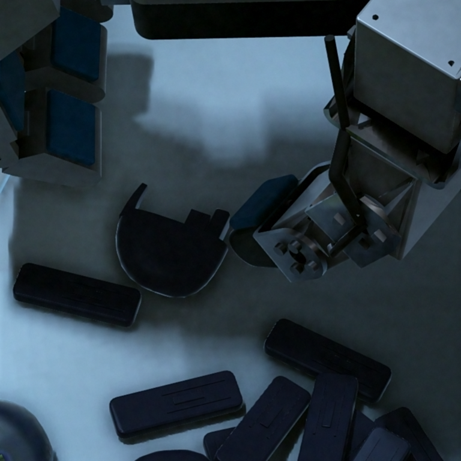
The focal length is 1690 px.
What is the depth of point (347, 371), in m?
0.542
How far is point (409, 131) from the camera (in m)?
0.436
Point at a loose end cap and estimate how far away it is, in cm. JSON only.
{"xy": [165, 272], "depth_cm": 55.4}
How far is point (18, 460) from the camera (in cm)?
51.0
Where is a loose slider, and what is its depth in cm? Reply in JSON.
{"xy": [271, 419], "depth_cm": 52.7}
